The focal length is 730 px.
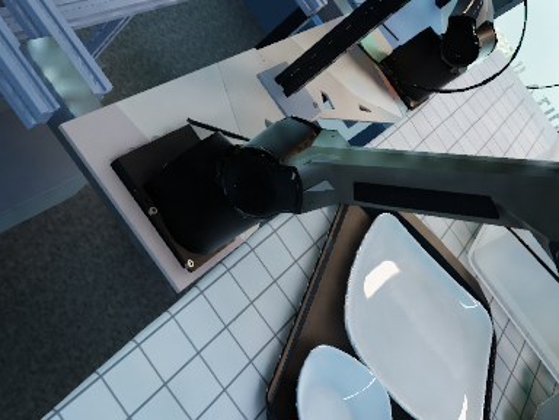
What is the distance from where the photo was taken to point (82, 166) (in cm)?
72.1

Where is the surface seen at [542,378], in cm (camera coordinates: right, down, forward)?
(38.0, 24.3, 106.2)

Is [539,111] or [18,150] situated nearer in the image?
[18,150]

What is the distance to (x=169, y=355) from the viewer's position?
63.7 cm

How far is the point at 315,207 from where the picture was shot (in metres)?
0.601

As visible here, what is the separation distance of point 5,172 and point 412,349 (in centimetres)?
79.5

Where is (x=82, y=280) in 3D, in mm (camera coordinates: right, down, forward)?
(-407, 146, 1513)

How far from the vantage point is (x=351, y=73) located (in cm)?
110.1

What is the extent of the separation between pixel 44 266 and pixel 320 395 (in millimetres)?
903

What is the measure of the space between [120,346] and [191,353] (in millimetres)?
897

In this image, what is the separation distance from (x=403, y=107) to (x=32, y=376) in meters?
0.823

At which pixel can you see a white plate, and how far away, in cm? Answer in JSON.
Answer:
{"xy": [415, 356], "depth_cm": 85.7}

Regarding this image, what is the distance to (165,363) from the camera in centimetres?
63.0

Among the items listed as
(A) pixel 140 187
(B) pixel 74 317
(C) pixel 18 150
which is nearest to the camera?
(A) pixel 140 187

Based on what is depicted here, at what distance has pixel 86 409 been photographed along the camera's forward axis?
561 mm

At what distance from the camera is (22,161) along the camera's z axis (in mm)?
1316

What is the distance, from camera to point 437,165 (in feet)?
1.853
